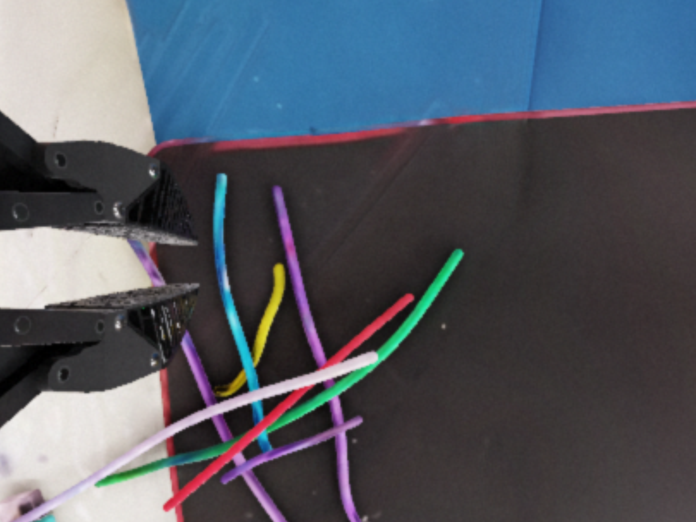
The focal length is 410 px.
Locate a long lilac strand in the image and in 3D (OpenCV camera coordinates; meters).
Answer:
(238, 400), at (-0.065, 0.084, 0.241)

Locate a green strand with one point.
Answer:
(432,289)

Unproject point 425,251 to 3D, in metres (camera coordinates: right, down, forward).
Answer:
(0.051, -0.006, 0.267)

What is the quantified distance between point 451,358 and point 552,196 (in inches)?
5.03

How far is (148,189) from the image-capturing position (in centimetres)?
14.1

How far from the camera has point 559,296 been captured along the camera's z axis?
0.885 feet

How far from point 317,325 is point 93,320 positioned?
16.2 cm

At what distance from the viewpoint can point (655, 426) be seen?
0.899 feet

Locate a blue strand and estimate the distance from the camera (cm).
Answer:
[231,311], 25.0 cm

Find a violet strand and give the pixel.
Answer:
(353,423)

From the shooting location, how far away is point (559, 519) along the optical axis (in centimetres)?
27.1

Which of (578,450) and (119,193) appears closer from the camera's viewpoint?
(119,193)

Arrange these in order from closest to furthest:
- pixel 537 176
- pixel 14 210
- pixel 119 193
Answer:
1. pixel 14 210
2. pixel 119 193
3. pixel 537 176

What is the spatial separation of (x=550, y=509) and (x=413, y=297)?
177 millimetres

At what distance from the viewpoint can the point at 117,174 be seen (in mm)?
125

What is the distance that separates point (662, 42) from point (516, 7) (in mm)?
104

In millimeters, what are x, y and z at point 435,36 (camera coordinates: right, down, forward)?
(58, -146, 267)

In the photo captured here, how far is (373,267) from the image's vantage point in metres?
0.266

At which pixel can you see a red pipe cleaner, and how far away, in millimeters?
(253, 433), 238 millimeters

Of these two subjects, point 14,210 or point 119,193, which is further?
point 119,193

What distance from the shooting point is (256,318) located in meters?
0.265

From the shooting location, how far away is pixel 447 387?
10.54 inches
